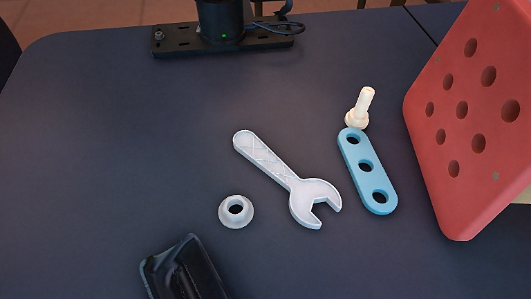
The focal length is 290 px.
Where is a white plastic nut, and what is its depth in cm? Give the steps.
Position in the image: (224, 212)
Opposite edges: (218, 212), (253, 212)
Size in pixels = 253 − 218 = 35 px
True size ≈ 3.2 cm
Distance from the camera = focal length × true size ÷ size in pixels = 290 × 3.2 ÷ 35 = 26.5 cm
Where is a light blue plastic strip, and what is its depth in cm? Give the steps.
Position in the image: (352, 153)
Opposite edges: (344, 128), (387, 213)
Size in pixels = √((387 − 344)² + (213 − 128)²) = 95 px
True size ≈ 10.1 cm
Distance from the camera = focal length × true size ÷ size in pixels = 290 × 10.1 ÷ 95 = 30.8 cm
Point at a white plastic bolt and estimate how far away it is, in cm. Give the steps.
Position in the image: (354, 118)
Opposite edges: (354, 127), (367, 86)
Size in pixels = √((367 − 354)² + (127 − 86)²) = 43 px
True size ≈ 4.9 cm
Distance from the camera = focal length × true size ÷ size in pixels = 290 × 4.9 ÷ 43 = 33.0 cm
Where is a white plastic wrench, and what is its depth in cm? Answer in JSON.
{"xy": [299, 207], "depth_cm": 27.1}
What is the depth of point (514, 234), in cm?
26.6
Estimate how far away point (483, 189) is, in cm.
21.4
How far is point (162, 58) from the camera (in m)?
0.401
